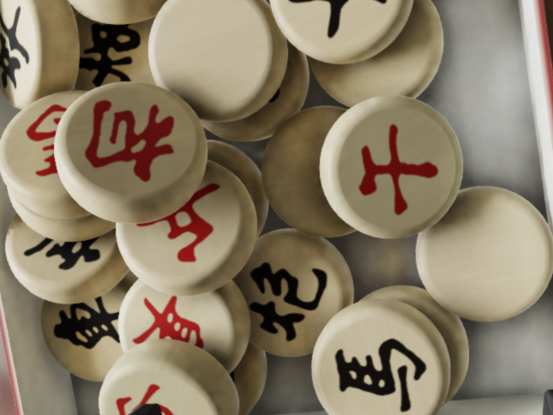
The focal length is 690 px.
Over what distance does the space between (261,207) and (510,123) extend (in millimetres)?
92

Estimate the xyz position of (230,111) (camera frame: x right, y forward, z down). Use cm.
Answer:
(-1.5, 22.6, -3.1)

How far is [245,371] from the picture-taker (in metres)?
0.252

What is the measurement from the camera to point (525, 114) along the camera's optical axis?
233 millimetres

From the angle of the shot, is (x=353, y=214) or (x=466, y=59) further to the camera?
(x=466, y=59)

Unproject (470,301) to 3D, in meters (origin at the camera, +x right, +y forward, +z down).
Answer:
(0.065, 0.229, 0.032)

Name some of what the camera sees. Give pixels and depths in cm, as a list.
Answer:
- xiangqi disc (34, 15): 23.4 cm

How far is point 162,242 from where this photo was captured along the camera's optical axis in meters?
0.224

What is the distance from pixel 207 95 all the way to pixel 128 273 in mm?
80

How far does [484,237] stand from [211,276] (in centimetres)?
9.1

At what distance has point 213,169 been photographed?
0.230m

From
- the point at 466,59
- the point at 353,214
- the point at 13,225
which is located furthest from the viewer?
the point at 13,225

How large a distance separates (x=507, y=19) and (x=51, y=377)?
21.7 cm

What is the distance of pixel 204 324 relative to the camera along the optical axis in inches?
9.29

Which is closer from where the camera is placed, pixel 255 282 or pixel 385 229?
pixel 385 229

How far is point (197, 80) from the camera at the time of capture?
0.745ft

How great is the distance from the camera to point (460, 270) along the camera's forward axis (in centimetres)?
22.8

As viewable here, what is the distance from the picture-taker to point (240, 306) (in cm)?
23.8
